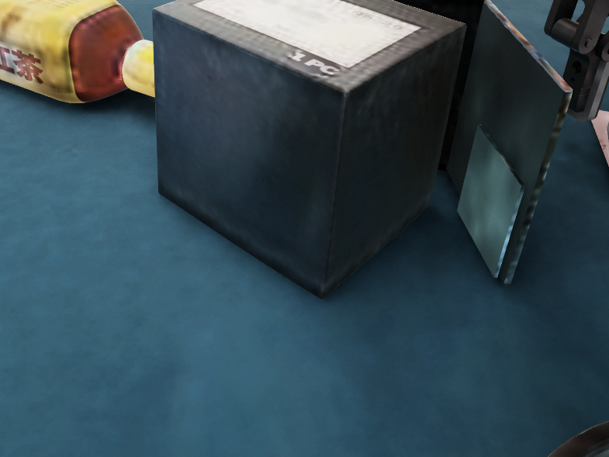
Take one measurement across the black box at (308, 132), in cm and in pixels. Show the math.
True size ≈ 16.5 cm
Endpoints: (155, 107), (546, 173)
Size in pixels = √((546 - 155)² + (173 - 107)²) = 397 px
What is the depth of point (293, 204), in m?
0.258
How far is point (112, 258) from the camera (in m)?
0.285
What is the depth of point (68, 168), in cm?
33.9
